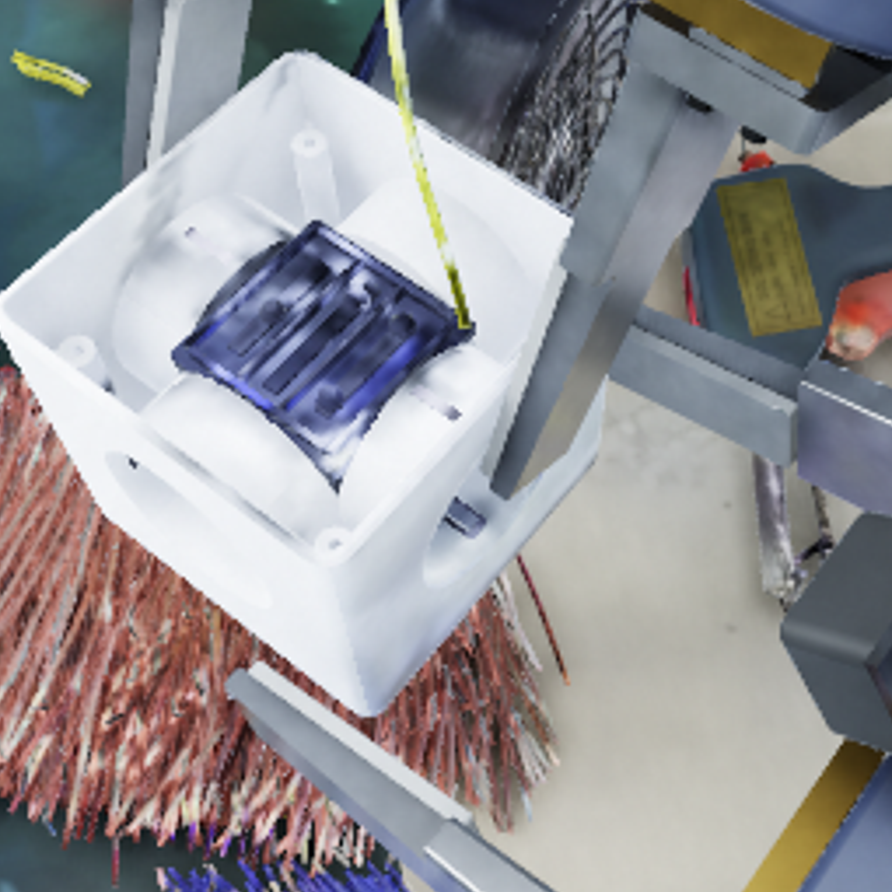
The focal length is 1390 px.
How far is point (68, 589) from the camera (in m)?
0.431
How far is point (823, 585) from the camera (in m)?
0.183
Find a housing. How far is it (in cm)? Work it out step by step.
Position in the image: (306, 278)
Edge pixels: (164, 154), (510, 562)
Size in pixels = √((510 - 164)² + (562 - 154)²) = 535 px
Physical size ≈ 9.9 cm
Distance from the camera = focal length · physical size / size in pixels = 1390 · 9.9 / 535 = 25.7 cm
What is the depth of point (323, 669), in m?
0.255
